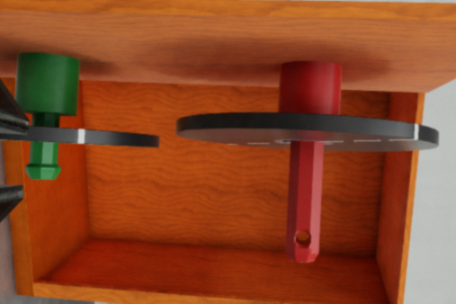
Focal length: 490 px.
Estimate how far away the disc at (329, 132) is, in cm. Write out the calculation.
True size ≈ 12.5 cm
Edges: (175, 125), (438, 137)
Apparent size = √((438 - 175)² + (137 - 125)²) = 263 px
Distance = focal length × true size / apparent size = 490 × 12.5 / 263 = 23.3 cm
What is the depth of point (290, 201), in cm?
26.6
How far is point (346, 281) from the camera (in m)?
0.46
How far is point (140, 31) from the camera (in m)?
0.21
